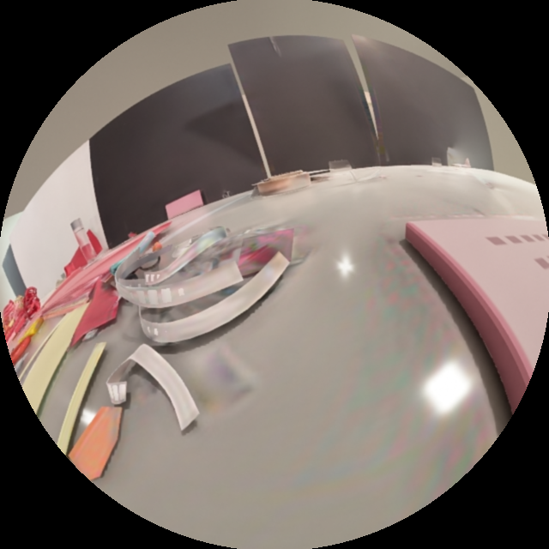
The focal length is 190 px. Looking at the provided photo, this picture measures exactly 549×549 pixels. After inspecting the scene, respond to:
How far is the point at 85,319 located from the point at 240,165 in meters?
0.636

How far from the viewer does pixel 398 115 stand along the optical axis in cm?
47.6

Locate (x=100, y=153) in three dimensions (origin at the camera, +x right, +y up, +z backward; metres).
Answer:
(-0.788, 0.547, -0.478)

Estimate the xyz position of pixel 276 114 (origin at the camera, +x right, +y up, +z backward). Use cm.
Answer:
(0.7, 53.9, -48.4)

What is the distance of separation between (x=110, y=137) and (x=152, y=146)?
0.285 meters

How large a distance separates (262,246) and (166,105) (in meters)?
0.850

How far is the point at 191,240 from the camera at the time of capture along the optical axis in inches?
5.42

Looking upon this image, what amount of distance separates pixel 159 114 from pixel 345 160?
2.505 ft

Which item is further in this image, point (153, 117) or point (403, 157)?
point (403, 157)

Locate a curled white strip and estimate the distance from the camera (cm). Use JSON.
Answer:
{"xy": [171, 380], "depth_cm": 4.5}

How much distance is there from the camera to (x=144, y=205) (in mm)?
592

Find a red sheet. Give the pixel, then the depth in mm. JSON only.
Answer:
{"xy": [107, 260], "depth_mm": 253}

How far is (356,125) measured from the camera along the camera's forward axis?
0.533 m

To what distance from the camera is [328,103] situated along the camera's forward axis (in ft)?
1.556

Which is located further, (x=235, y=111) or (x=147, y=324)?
(x=235, y=111)

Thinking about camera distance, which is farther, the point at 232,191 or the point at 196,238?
the point at 232,191

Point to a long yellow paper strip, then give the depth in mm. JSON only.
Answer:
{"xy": [99, 349], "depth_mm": 65}

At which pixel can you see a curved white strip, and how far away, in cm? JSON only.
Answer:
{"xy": [242, 304], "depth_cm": 6.9}

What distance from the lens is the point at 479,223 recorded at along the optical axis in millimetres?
65

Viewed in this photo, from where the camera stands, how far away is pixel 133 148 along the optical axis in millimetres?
505

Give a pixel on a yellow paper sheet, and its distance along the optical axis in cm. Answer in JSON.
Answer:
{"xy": [67, 334], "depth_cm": 8.8}

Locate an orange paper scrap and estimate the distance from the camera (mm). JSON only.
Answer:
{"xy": [112, 418], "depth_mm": 35}

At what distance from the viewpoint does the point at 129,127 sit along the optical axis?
46.5cm
